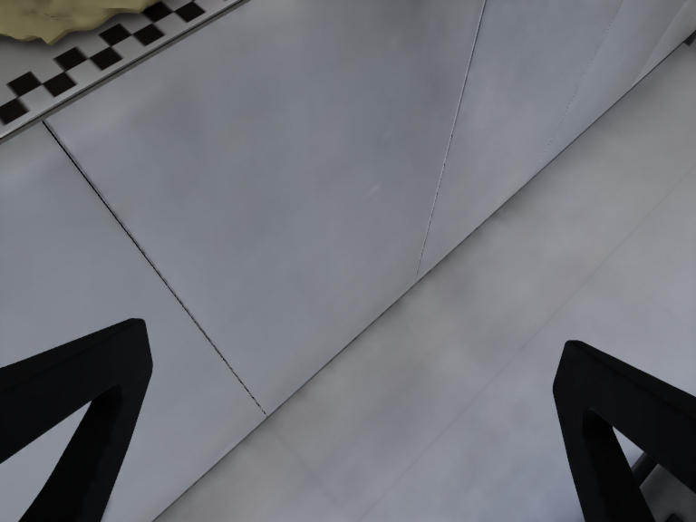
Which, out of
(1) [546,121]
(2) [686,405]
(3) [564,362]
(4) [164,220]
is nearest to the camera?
(2) [686,405]

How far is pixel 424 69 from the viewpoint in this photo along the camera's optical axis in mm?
510

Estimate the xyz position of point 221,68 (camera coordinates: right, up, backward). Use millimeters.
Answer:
(-80, 121, -326)

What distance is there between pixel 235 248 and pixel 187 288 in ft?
0.184

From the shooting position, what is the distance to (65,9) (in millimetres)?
282

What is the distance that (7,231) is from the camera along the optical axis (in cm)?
29.5

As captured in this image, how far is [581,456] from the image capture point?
10.0 centimetres

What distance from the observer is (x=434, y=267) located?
120.7cm

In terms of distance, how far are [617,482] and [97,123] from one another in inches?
11.65

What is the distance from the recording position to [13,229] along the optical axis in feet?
0.974

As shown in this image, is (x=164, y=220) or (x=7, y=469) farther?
(x=7, y=469)

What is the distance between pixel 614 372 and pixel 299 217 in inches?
17.97

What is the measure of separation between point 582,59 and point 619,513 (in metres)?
0.926

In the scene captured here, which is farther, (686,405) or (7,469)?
(7,469)

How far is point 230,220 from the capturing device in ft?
1.466

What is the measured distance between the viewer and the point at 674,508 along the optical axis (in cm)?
80.2

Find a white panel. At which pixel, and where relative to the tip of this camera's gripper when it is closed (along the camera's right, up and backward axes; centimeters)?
(499, 125), offset (23.0, 22.6, -67.5)

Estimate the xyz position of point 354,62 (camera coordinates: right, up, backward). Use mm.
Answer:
(6, 162, -421)
